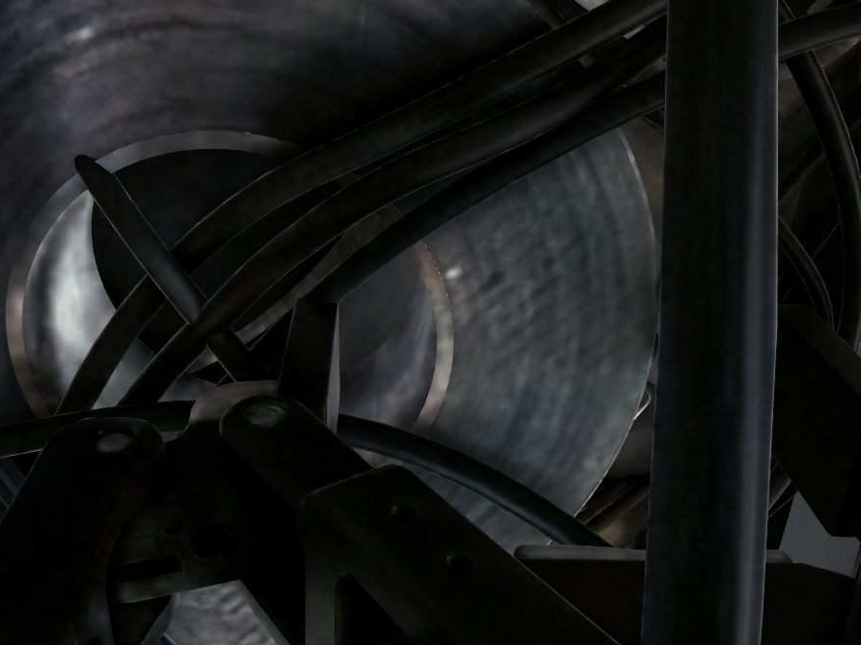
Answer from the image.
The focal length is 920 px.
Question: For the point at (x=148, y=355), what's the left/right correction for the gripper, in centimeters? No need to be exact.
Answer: 8 cm to the left.

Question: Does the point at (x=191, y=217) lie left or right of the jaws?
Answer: Left.

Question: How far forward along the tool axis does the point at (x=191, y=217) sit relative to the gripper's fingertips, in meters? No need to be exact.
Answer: 0.06 m.

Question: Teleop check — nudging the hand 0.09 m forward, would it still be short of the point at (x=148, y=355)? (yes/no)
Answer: No.

